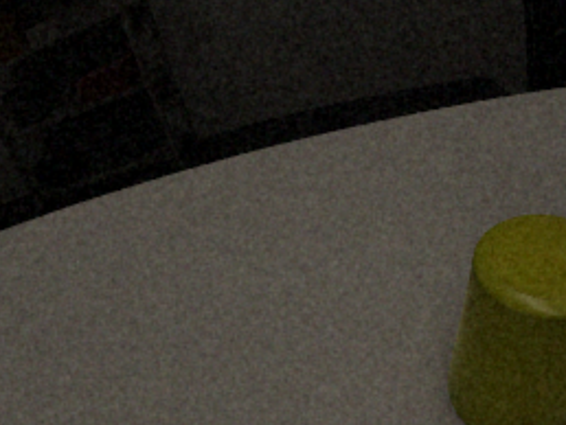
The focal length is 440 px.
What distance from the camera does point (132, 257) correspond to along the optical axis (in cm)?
37.3

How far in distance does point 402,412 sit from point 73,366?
22.6cm

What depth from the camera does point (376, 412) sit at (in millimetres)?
196

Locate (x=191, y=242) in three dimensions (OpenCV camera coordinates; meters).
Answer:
(-0.077, 0.025, 0.367)

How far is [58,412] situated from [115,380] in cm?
4.8

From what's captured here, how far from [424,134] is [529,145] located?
0.11m

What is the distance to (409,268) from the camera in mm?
273

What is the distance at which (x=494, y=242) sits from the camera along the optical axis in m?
0.15

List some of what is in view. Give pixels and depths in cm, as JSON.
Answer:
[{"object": "yellow cup", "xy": [507, 338], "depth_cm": 13.5}]

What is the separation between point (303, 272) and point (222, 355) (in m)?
0.08

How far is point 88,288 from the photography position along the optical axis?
353mm

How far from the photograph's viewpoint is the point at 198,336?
0.27 meters

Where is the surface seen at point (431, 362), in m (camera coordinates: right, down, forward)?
(0.077, 0.078, 0.211)

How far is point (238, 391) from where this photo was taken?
22.9cm

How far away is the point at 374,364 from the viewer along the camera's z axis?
0.724 feet

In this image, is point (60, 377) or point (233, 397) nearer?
point (233, 397)

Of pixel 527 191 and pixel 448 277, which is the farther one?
pixel 527 191
